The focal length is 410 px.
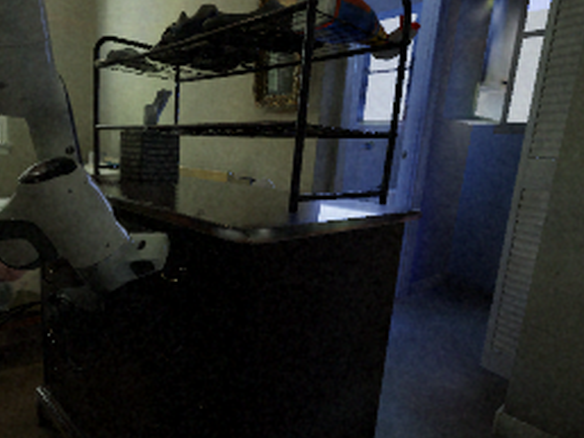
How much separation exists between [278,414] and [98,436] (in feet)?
1.769

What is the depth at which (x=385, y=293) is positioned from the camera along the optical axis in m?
0.876

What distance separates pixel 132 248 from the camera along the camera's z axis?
523 mm

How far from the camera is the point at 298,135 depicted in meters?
0.655

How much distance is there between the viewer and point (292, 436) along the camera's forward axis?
0.700m

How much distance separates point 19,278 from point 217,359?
1.279 m

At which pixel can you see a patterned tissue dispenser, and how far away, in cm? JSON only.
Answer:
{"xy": [157, 157], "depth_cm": 95.9}

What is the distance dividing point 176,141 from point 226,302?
578mm

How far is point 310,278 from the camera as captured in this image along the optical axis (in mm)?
662

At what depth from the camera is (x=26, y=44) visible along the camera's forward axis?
14.07 inches

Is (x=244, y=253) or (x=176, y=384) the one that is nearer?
(x=244, y=253)

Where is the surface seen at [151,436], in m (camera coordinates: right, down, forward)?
(-0.268, 0.411, 0.716)

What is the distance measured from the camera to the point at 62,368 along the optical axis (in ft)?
3.375

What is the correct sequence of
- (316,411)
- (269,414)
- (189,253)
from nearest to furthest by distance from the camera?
1. (189,253)
2. (269,414)
3. (316,411)

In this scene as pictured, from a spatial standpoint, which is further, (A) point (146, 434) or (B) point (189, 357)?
(A) point (146, 434)

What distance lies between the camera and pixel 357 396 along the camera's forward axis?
33.99 inches

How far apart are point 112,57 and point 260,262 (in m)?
0.801

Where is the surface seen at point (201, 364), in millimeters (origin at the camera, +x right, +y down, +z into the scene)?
(-145, 226, 608)
